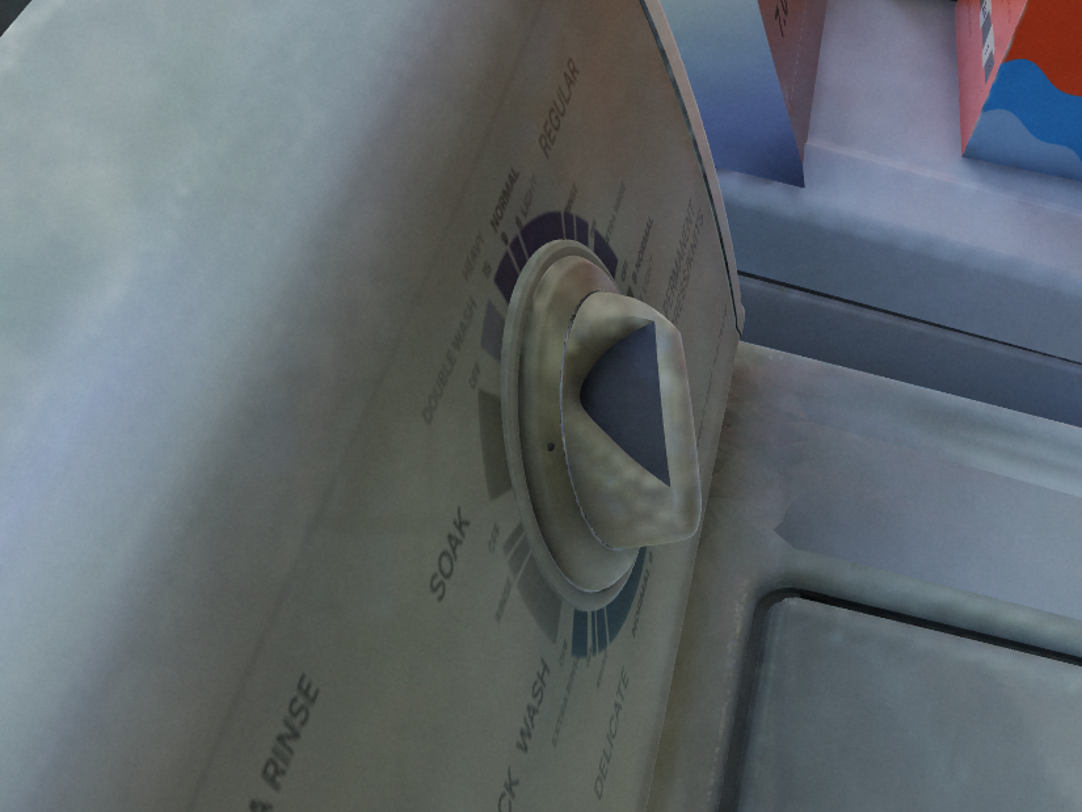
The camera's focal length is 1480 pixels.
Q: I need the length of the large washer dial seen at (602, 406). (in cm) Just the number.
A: 6.6
